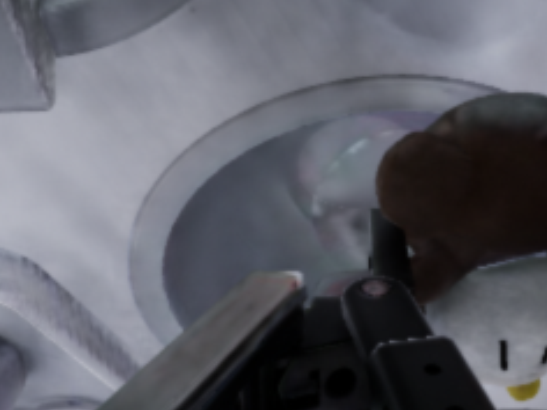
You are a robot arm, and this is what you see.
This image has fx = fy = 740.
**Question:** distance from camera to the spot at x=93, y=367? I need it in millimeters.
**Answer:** 255 millimeters from the camera.

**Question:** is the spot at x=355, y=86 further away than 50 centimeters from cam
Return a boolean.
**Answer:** false

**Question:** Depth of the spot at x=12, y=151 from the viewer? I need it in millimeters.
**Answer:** The spot at x=12, y=151 sits about 214 millimeters away.

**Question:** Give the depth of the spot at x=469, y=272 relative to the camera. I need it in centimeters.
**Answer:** 15.0 centimeters or so.

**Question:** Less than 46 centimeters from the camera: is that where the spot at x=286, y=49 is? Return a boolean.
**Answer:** true

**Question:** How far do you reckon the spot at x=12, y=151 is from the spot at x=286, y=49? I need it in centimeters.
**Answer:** It comes to 8.3 centimeters.

